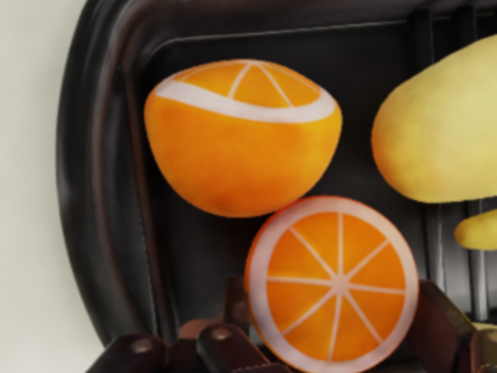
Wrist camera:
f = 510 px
planar TCP move to pixel 313,39 (inches; positive means left and up): +0.1, +3.3
pixel 313,39 forward separation from fingertips along the tool axis (inches): 1.5
